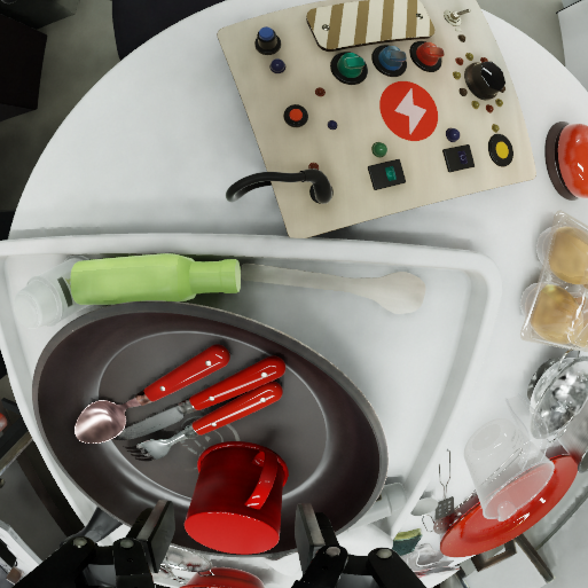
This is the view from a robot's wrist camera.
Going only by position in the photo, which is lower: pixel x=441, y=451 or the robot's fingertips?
the robot's fingertips
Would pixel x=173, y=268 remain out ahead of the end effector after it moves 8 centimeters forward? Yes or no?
no
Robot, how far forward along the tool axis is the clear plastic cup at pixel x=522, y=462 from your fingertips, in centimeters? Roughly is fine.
4 centimeters
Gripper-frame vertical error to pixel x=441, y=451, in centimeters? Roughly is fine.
2 centimeters down
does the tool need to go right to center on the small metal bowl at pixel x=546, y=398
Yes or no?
yes
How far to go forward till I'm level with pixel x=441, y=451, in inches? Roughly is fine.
4 inches
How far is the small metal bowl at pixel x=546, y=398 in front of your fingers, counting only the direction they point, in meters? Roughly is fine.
0.09 meters
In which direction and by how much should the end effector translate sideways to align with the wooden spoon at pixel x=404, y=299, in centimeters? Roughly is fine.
12 centimeters right
